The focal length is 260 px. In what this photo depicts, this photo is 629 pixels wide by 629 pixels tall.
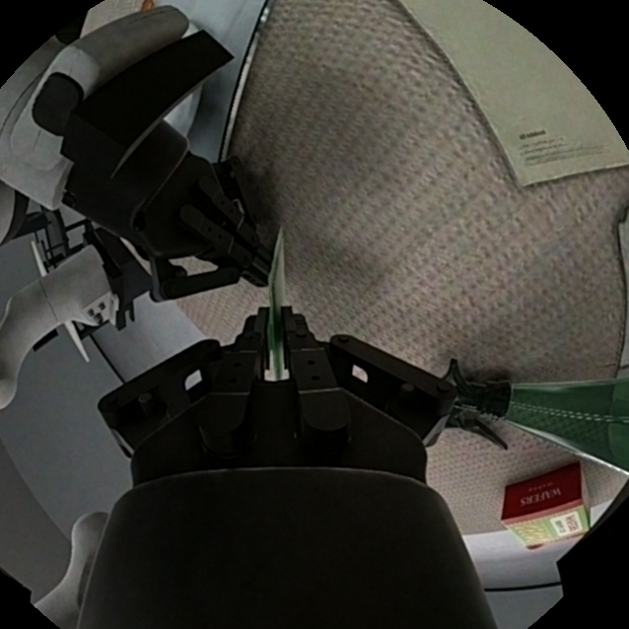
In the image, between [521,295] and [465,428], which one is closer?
[521,295]

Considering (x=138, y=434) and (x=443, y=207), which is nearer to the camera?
(x=138, y=434)

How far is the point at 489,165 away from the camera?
0.113m

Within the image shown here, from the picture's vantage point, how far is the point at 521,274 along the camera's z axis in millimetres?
132

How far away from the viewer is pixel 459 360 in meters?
0.182

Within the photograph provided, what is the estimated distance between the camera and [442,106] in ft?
0.354

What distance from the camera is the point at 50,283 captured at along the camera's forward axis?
1.031 feet

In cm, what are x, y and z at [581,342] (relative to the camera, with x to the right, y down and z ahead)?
(19.6, 1.6, 12.0)

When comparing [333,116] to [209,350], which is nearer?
[209,350]

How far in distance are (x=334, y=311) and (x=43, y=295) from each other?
0.527m

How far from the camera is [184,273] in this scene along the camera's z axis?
0.139m

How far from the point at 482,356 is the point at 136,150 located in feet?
0.830

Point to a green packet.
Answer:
(275,327)

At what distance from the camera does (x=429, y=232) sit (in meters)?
0.153

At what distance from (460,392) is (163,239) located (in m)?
0.227

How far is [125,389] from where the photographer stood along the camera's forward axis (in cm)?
7.2

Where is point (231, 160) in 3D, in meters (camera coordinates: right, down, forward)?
(-0.060, -0.117, 0.167)

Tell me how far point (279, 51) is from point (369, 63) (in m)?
0.070
